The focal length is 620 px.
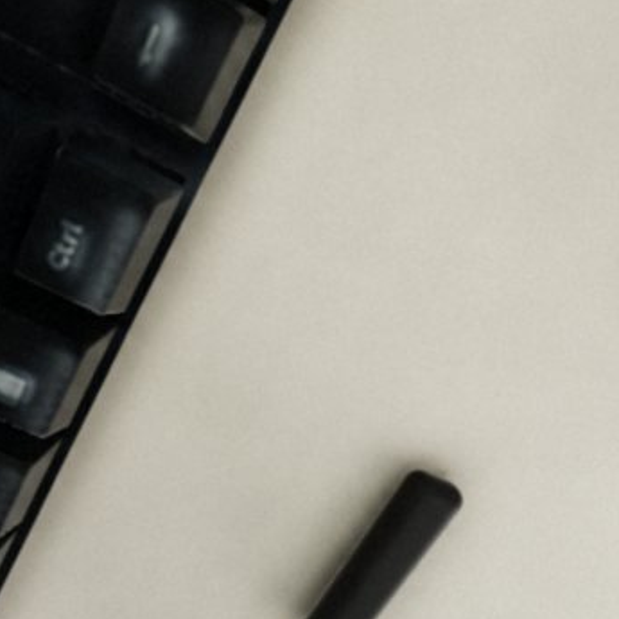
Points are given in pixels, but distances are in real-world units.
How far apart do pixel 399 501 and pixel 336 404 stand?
2.4 centimetres

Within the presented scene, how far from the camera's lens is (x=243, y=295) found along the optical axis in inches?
4.58

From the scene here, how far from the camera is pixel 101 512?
0.129 m

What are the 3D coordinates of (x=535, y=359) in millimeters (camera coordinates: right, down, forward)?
(42, 11, 127)

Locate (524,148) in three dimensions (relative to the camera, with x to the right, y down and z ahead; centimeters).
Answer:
(3.4, -2.5, 11.4)

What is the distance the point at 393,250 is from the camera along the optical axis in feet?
0.384

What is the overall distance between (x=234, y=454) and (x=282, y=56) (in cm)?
7.5

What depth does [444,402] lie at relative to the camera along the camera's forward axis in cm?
12.8

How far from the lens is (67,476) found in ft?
0.410

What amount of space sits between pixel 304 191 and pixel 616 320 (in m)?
0.064

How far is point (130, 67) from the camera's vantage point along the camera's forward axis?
0.259 ft

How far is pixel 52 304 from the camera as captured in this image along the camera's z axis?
0.092 meters

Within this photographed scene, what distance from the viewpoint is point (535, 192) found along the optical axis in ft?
0.382

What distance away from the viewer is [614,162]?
0.116 metres

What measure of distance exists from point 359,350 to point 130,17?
0.070 meters

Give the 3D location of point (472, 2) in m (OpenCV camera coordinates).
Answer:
(0.023, -0.045, 0.106)
